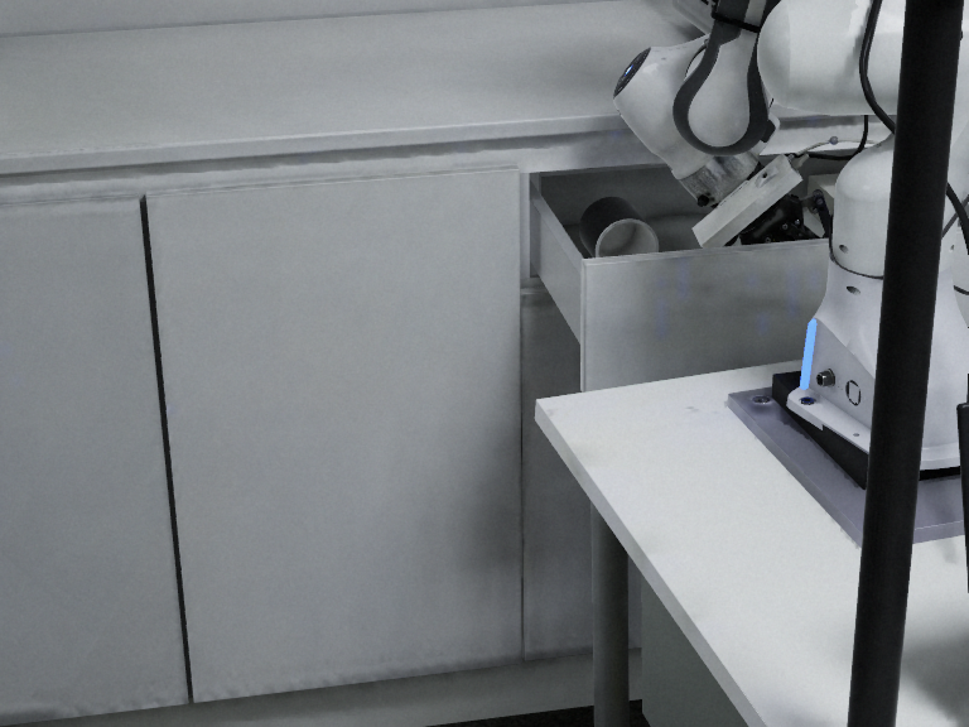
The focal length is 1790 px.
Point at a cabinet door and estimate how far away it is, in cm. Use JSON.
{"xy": [304, 456], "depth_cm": 227.5}
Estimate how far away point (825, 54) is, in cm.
151.8
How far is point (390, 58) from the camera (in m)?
2.412
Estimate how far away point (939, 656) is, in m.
1.358
